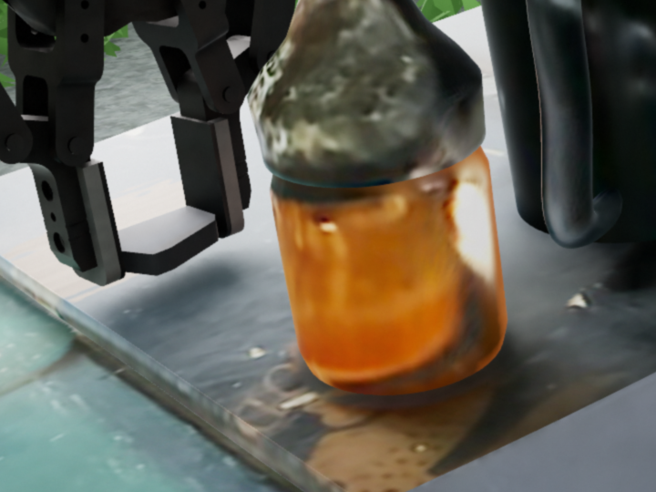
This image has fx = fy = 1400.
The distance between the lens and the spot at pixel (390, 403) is 34.9 cm.
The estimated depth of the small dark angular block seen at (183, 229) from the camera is 42.5 cm.
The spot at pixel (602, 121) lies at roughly 39.2 cm from the camera.
